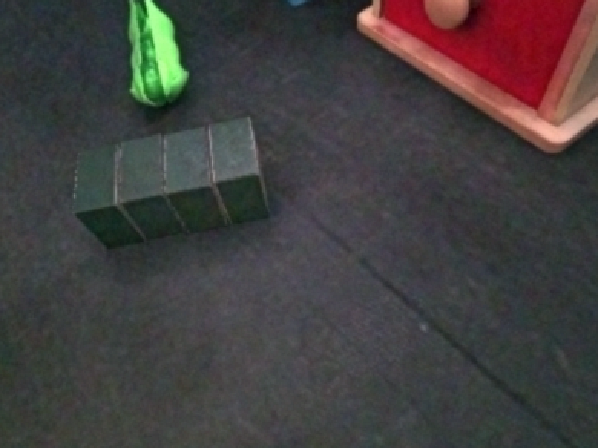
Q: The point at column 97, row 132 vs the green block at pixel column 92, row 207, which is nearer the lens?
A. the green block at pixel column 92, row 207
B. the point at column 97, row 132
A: A.
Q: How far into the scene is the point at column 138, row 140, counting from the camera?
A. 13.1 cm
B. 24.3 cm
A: B.
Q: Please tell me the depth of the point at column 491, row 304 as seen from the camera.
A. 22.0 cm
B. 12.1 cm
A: A.
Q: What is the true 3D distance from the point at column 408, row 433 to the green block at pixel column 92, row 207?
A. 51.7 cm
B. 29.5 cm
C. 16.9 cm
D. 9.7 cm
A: C.
